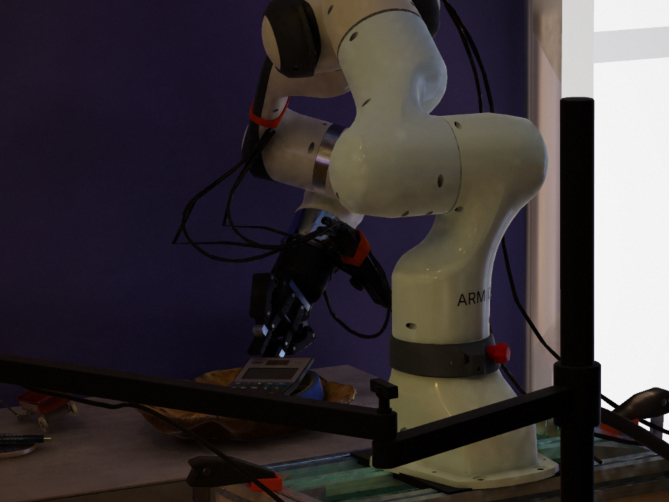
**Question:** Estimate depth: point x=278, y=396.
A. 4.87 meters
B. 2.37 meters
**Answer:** B.

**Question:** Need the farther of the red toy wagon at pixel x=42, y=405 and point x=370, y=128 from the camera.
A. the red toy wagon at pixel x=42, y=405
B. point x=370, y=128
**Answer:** A.

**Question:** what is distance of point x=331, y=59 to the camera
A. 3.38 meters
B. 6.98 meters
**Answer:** A.

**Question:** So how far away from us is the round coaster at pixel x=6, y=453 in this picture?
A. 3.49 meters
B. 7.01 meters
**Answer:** A.

